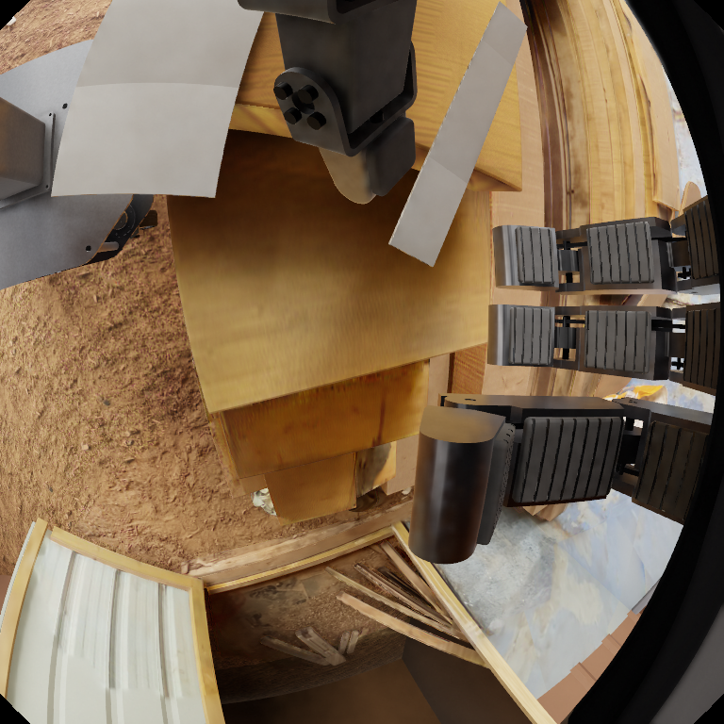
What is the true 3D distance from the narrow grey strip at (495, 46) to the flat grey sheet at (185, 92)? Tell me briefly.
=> roughly 14.4 cm
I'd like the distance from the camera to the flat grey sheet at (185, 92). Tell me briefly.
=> 7.7 cm from the camera.
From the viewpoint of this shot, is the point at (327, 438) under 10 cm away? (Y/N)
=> N
